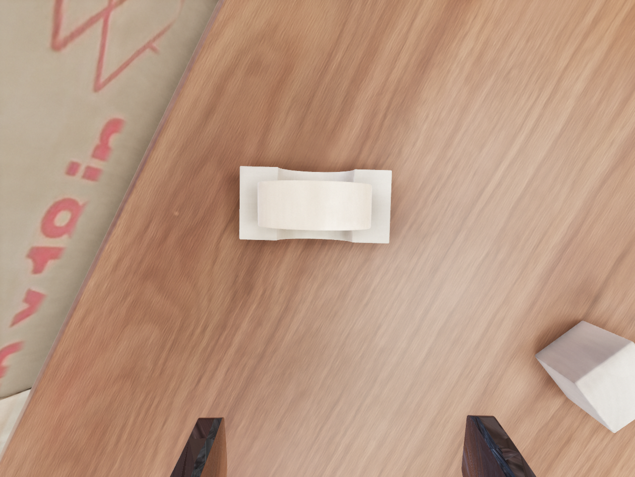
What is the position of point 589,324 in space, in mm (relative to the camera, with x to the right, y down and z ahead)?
(128, 40, 171)

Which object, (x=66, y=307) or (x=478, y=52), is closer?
(x=478, y=52)

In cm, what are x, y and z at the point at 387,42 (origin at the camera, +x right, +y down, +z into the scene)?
(3.2, -9.0, 16.8)

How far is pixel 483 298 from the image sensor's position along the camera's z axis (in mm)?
178

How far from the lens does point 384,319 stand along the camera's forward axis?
0.179 meters

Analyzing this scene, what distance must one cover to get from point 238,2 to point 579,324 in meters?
0.221

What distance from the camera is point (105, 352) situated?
7.20 inches

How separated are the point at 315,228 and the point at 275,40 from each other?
0.348 feet

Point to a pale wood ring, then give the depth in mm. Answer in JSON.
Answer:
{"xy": [299, 199], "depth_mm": 112}

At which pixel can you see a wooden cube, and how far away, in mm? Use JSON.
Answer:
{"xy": [603, 368], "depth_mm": 149}

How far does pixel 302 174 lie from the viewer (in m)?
0.157

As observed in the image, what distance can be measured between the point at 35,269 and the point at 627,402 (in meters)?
0.267

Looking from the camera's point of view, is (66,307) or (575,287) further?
(66,307)

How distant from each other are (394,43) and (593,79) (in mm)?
93

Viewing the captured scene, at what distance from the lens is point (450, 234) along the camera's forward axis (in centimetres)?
17.5

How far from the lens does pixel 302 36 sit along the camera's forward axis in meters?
0.168

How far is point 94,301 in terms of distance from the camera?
18.1 centimetres

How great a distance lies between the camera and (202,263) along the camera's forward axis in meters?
0.178

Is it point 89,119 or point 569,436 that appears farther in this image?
point 569,436
